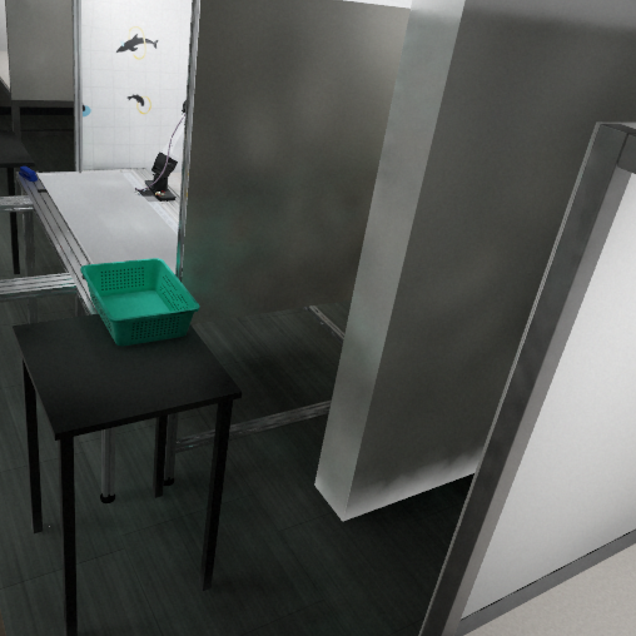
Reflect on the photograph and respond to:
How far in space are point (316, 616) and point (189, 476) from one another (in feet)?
2.385

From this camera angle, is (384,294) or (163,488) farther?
(163,488)

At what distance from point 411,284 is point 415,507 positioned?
100.4 centimetres

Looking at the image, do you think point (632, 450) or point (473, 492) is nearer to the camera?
point (473, 492)

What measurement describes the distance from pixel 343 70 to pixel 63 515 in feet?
4.757

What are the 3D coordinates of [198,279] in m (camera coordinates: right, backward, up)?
(-0.374, -2.123, 0.121)

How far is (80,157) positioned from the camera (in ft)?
9.723

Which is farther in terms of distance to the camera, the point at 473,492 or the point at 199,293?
the point at 199,293

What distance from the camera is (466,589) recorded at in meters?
1.172

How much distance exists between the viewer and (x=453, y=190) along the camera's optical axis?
6.362 ft

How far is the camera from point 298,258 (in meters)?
2.286

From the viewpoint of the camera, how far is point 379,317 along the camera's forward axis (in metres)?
2.115

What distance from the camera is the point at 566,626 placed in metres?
1.308

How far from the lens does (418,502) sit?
2638mm

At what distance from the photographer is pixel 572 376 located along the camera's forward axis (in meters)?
1.083

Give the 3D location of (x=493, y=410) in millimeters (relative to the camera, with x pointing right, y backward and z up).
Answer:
(689, -2667, -359)

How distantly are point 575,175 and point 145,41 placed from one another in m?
1.867
